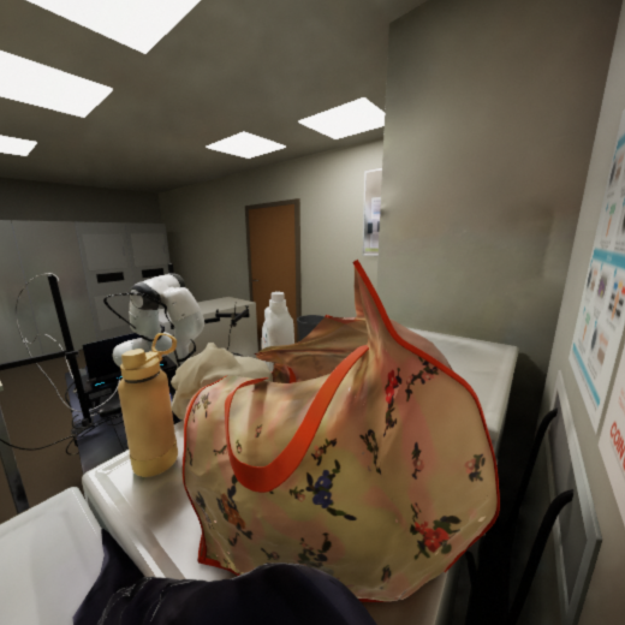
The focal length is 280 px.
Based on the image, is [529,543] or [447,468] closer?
[447,468]

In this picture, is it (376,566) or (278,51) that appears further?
(278,51)

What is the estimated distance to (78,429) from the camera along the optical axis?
122.3cm

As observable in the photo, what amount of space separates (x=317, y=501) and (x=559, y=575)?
0.637 m

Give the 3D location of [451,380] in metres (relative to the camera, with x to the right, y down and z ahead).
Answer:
(0.156, 0.080, 0.350)

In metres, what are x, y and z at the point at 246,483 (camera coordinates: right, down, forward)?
(-0.083, 0.208, 0.341)

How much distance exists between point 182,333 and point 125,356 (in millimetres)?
505

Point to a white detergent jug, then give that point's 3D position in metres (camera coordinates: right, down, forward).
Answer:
[284,326], at (-0.102, 0.048, 0.910)

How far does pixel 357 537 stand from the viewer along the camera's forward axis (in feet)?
1.089

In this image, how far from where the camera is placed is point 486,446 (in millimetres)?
377

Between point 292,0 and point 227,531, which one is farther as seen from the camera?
point 292,0

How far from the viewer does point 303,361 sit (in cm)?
65.7

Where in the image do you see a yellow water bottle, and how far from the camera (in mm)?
(136, 397), 510 mm

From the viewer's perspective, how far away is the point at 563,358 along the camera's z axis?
97.5 cm

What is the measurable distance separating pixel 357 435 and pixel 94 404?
161.5 cm

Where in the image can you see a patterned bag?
(353, 432)

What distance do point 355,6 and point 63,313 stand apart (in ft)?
6.027

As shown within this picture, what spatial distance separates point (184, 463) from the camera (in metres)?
0.456

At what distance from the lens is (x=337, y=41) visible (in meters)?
1.448

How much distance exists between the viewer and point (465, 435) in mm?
354
